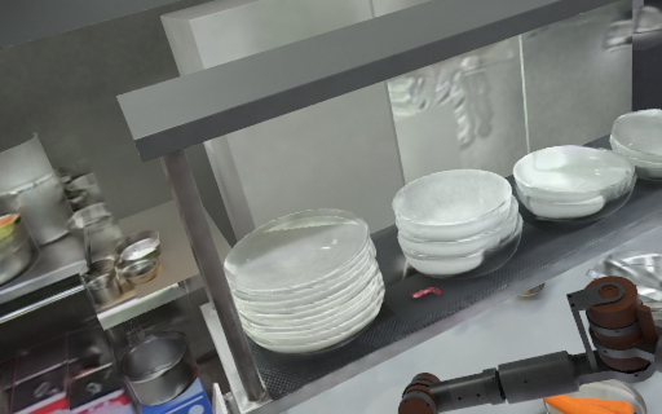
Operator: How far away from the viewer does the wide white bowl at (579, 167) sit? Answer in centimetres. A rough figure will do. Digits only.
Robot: 109
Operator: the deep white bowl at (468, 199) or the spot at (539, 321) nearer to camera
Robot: deep white bowl at (468, 199)
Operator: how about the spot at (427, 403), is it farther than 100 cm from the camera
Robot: no
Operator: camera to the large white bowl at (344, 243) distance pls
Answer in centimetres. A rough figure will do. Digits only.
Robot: 88
